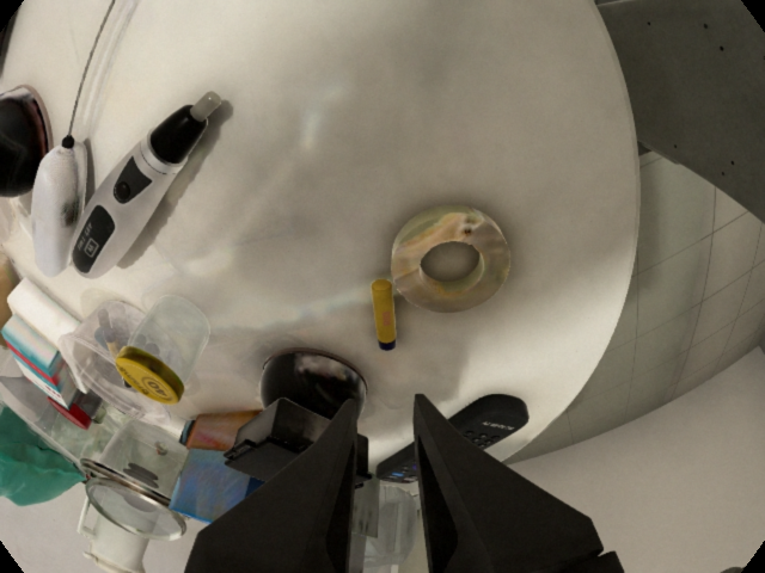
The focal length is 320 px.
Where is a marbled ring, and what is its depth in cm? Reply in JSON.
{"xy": [494, 263], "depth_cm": 12.4}
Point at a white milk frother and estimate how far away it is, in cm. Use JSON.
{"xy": [65, 192], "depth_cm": 9.2}
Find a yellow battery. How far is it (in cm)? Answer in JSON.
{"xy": [385, 332], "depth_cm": 15.2}
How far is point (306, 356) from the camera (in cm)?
17.4
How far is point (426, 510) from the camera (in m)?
0.077
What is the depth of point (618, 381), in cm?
144.1
